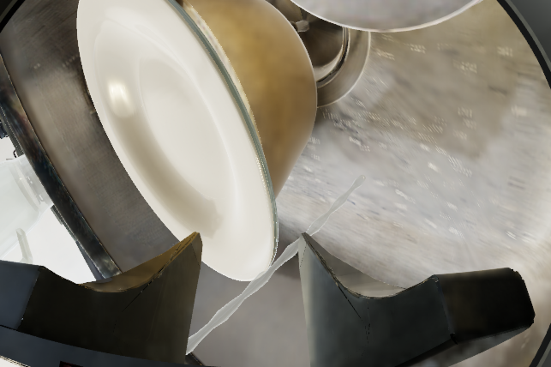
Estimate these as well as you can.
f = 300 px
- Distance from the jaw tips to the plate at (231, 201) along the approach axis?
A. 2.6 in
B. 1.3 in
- B.
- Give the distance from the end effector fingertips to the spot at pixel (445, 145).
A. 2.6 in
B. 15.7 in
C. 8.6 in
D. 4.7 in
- D.
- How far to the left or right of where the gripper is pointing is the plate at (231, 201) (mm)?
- left: 11 mm
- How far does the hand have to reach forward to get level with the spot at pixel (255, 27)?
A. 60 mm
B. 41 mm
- A.
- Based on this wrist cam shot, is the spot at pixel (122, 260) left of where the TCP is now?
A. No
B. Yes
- B.
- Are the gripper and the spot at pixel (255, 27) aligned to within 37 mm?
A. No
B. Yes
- A.
